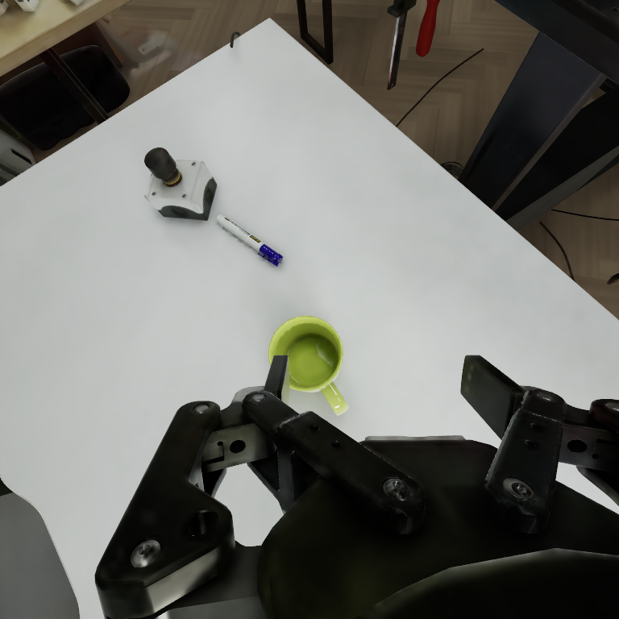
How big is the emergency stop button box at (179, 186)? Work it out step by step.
Physical span ~ 9.0 cm
Opposite edges: (177, 218), (181, 159)
Span in pixels = sqrt((181 - 177)**2 + (218 - 159)**2) = 59 px
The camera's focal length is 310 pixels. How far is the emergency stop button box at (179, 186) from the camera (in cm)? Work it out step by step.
Depth = focal length * physical span / span in pixels = 310 * 9.0 / 59 = 47.3 cm
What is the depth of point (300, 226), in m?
0.51
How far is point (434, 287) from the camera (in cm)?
46.1
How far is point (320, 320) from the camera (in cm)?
36.2
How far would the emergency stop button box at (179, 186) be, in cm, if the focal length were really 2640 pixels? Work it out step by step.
Depth = focal length * physical span / span in pixels = 2640 * 9.0 / 59 = 402.7 cm
